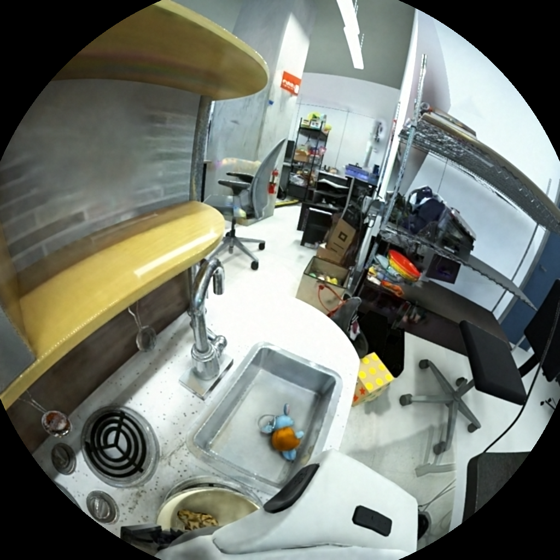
Please identify which of the spot at pixel [220, 262] and the faucet at pixel [202, 287] is nearest the camera. faucet at pixel [202, 287]
Tell me how far into the scene the office chair at pixel [491, 365] sits, measured from the camera. (in mm) 513
How much farther into the scene does the grey chair at pixel [251, 196] lie than the blue orange plush toy at pixel [287, 443] (mm)? 1154
